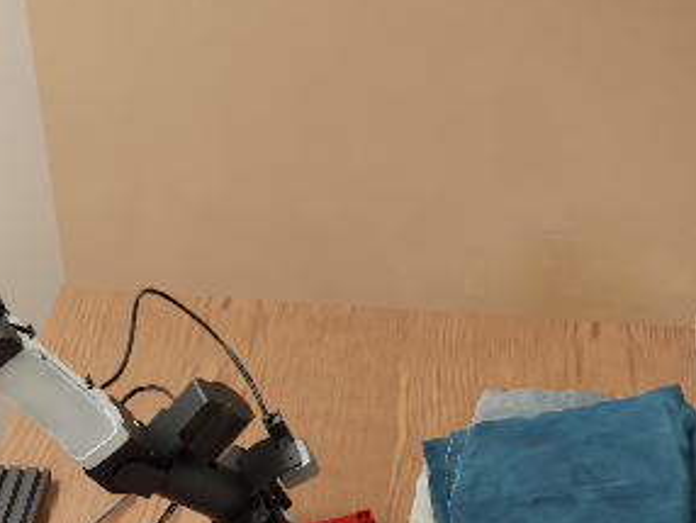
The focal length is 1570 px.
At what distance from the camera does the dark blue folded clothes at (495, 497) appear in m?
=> 1.67 meters
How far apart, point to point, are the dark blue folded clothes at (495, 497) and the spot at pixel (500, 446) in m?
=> 0.08 meters
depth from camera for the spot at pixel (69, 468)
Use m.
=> 1.81 meters
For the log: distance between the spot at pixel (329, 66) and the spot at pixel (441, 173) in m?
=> 0.20 meters
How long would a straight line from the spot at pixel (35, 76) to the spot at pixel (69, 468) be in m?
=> 0.47 meters
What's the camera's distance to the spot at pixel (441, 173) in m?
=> 1.89 meters
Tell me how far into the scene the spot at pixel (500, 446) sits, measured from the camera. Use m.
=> 1.73 meters
